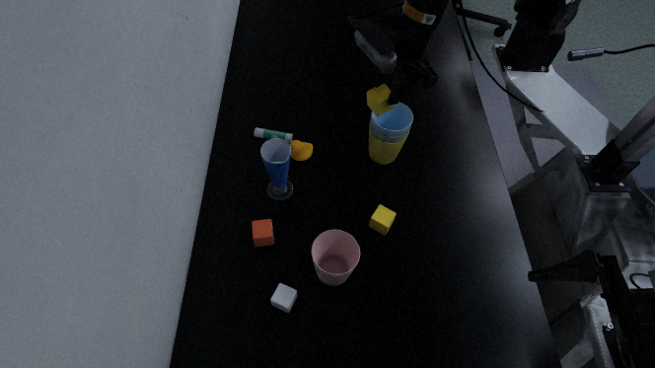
From the camera, how far is the yellow block near <379, 99>?
a. 66.9 centimeters b. 121.3 centimeters c. 20.4 centimeters d. 36.9 centimeters
a
what is distance between pixel <523, 356> and the white block near <282, 300>
a. 38.2 centimeters b. 26.2 centimeters c. 12.4 centimeters d. 18.0 centimeters
a
How do the white block near <282, 300> and pixel <366, 137> compare, which is closer to the camera?
a. pixel <366, 137> b. the white block near <282, 300>
b
